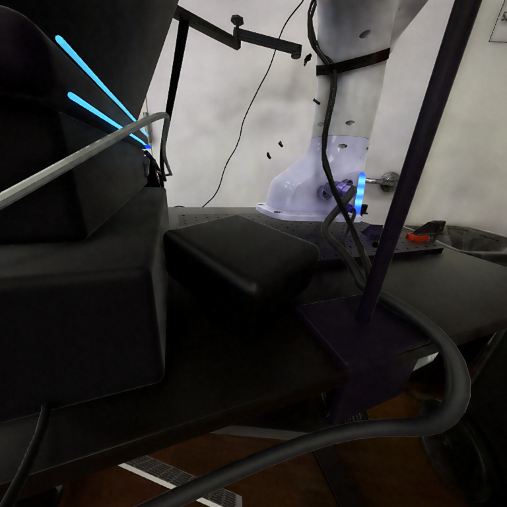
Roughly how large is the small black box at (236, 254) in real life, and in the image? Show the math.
Actual size ≈ 11.5 cm
Endpoints: (197, 223), (292, 300)
Size in pixels = √((292 - 197)² + (300 - 223)²) = 122 px
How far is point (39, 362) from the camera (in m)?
0.092
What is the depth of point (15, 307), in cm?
8.1
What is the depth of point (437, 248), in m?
0.368
